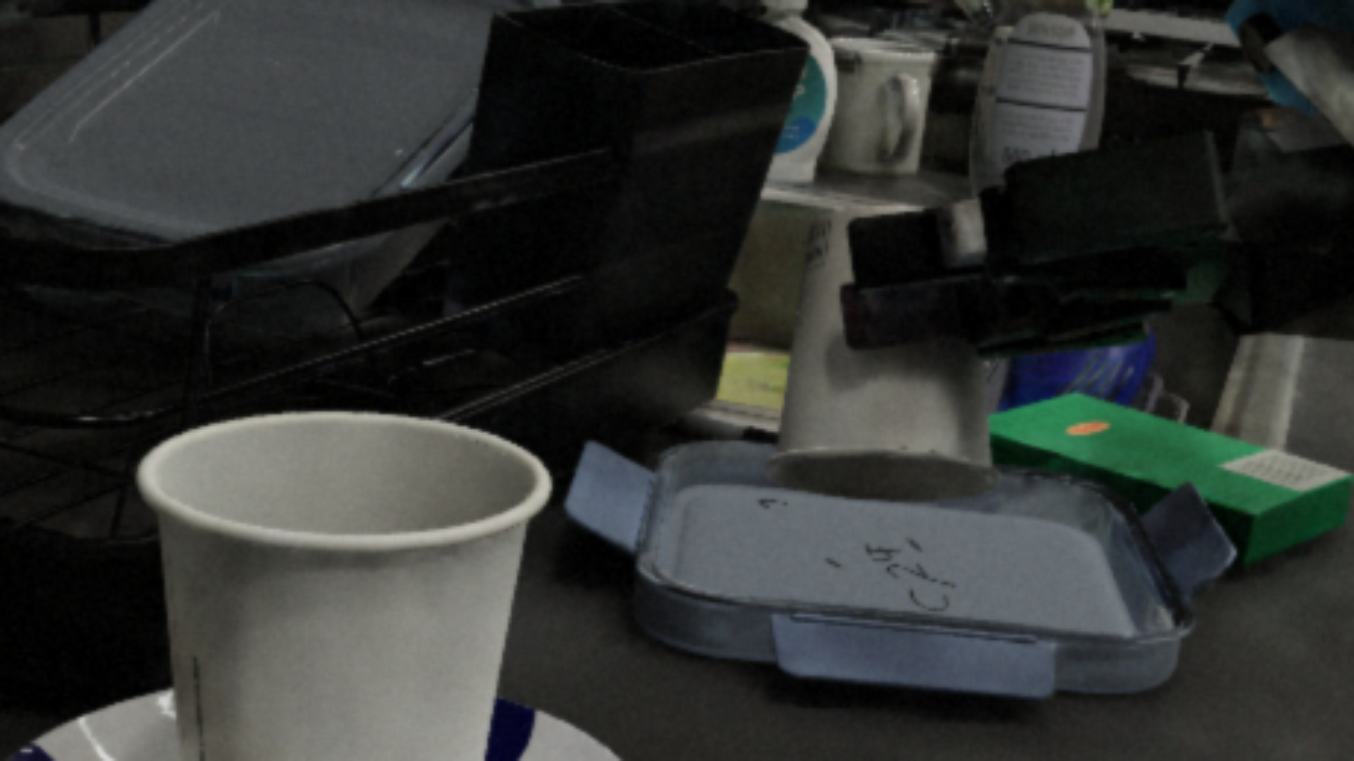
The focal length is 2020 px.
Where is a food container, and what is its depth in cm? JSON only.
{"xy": [970, 565], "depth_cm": 67.5}
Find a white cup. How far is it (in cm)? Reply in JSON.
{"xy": [330, 565], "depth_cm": 37.0}
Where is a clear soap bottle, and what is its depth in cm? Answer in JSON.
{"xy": [1050, 110], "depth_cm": 134.7}
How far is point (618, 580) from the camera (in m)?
0.636
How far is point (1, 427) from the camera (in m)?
0.669
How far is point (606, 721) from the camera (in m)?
0.537
